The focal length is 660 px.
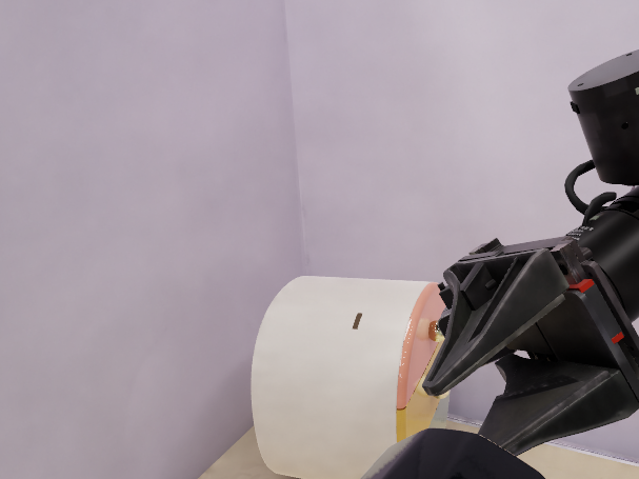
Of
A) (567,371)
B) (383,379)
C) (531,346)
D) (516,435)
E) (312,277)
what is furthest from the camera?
(312,277)

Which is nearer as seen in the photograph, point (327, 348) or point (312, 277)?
point (327, 348)

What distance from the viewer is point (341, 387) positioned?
0.667 meters

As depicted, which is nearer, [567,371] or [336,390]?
[567,371]

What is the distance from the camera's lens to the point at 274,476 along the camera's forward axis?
832 millimetres

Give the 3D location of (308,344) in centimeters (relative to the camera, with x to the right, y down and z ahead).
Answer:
(-1.1, 11.2, 69.2)

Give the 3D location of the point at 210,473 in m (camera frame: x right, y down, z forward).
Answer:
(-0.141, 0.303, 0.848)

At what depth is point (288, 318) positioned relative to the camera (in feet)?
2.360

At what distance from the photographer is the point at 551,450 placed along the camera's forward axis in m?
0.835

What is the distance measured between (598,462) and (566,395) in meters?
0.620

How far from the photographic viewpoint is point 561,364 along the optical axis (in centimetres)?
32.1

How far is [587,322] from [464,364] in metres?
0.066

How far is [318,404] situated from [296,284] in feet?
0.512

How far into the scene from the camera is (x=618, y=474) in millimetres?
781

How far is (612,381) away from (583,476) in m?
0.587

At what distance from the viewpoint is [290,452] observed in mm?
716

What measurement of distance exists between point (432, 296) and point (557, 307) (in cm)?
42.5

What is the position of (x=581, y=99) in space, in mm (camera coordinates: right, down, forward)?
(134, -71, 330)

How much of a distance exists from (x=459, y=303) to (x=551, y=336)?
0.050 metres

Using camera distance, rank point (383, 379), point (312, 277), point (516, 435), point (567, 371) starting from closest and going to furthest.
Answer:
1. point (516, 435)
2. point (567, 371)
3. point (383, 379)
4. point (312, 277)

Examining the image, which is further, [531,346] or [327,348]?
[327,348]

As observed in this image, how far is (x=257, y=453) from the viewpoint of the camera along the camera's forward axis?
2.886 feet

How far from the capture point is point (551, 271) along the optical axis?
10.97 inches
